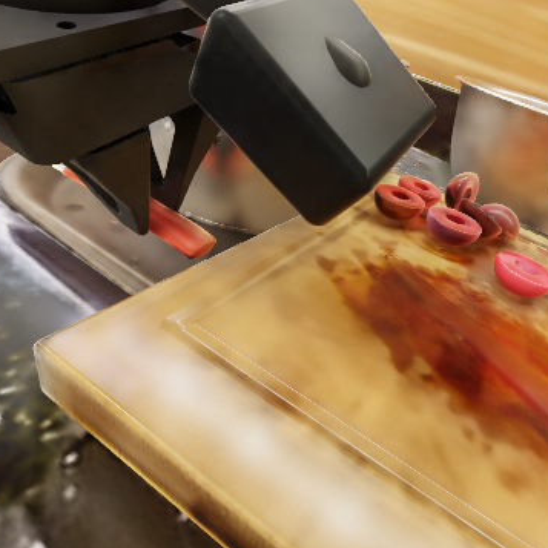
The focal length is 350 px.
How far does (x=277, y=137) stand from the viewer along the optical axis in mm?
66

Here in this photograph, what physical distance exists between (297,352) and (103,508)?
0.221 feet

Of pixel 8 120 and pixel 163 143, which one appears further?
pixel 163 143

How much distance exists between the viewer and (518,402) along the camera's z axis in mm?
108

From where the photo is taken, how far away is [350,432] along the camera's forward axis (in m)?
0.096

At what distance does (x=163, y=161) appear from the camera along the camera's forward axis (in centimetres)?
22.8

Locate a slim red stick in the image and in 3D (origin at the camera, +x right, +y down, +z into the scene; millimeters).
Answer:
[178, 234], at (-37, -21, 177)

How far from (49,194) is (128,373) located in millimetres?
174

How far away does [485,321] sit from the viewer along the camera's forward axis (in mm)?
142

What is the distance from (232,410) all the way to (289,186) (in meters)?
0.060

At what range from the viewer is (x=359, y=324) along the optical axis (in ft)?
0.426

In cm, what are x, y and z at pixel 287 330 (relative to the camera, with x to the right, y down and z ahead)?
(0.9, 1.8, 12.3)

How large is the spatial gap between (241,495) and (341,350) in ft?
0.169

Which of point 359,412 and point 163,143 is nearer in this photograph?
point 359,412

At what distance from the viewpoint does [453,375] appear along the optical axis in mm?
115

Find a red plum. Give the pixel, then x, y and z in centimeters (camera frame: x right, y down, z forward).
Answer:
(538,277), at (13.8, 0.1, 15.2)

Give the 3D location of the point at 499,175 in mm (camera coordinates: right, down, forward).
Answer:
(206, -89, 264)

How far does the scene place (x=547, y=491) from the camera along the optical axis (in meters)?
0.086
